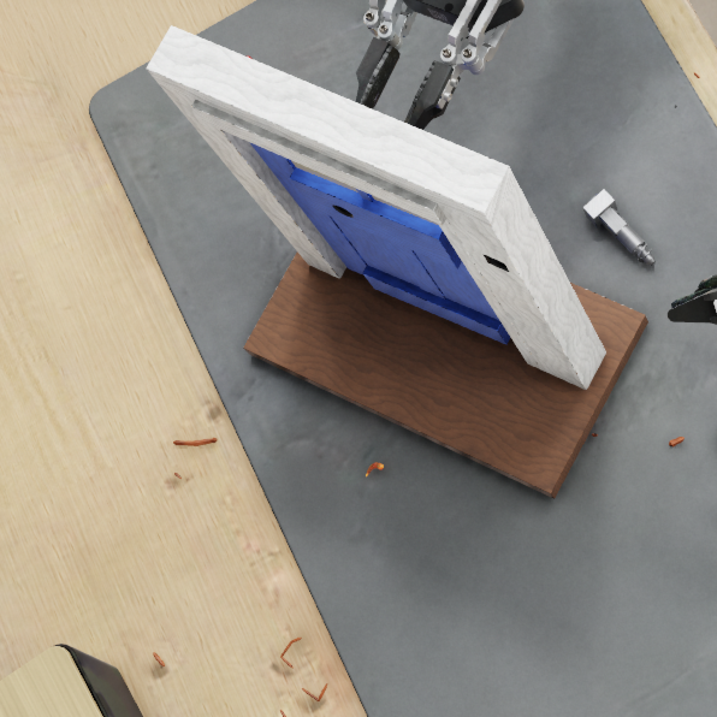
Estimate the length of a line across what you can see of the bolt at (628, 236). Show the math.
True size ~ 6.3 cm
Edge pixels: (590, 198), (654, 262)
Size in the image = sqrt((654 - 590)**2 + (262 - 198)**2) = 91 px
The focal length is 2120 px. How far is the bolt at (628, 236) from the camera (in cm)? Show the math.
Distance = focal length * true size / size in the image = 2120 * 6.3 / 91 = 146.8 cm
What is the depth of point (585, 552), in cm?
142.8
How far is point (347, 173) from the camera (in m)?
1.20
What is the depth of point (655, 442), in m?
1.44
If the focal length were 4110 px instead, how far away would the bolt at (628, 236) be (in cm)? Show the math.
Distance = focal length * true size / size in the image = 4110 * 6.3 / 91 = 284.5 cm
